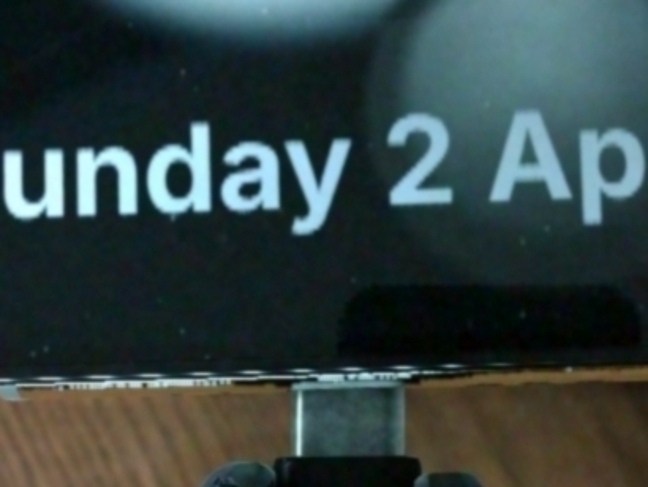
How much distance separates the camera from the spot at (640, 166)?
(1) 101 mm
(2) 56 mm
1
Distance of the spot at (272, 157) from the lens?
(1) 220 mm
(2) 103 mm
2
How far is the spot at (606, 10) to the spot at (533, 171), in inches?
0.5 in
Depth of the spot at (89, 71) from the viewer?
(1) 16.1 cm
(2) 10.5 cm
2
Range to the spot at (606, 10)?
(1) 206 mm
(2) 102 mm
2
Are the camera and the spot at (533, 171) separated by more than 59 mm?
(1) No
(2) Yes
2
